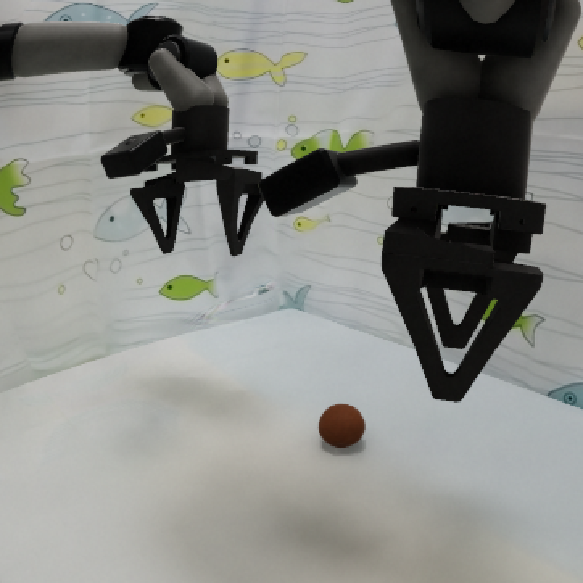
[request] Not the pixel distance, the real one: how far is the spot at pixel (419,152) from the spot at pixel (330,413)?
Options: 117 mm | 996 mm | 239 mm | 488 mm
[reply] 239 mm
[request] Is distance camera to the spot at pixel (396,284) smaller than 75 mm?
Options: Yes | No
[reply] No
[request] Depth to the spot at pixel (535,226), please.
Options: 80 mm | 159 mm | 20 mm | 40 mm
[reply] 159 mm
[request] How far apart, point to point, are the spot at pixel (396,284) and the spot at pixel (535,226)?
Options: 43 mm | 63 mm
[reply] 63 mm
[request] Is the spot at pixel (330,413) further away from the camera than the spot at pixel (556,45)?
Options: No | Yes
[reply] Yes
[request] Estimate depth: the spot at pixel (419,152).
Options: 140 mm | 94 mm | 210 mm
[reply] 210 mm
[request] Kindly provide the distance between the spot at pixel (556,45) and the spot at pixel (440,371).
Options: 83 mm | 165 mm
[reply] 165 mm
